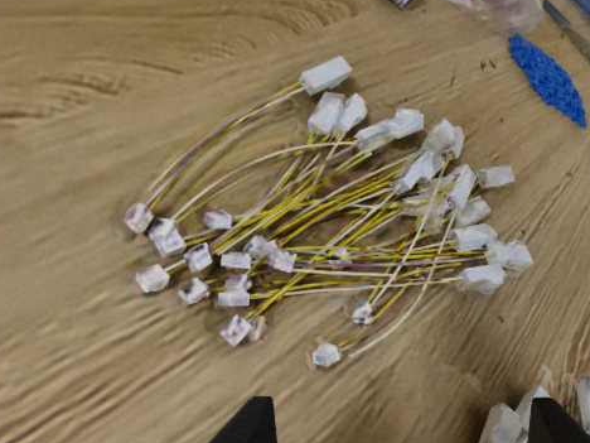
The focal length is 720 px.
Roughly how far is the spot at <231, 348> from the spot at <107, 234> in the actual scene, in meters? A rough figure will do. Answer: 0.06 meters
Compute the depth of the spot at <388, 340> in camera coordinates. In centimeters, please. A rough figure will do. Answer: 30 centimeters
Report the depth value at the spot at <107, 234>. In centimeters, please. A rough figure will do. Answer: 26 centimeters
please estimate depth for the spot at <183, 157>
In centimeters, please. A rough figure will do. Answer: 29 centimeters
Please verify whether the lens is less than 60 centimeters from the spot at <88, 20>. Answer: yep
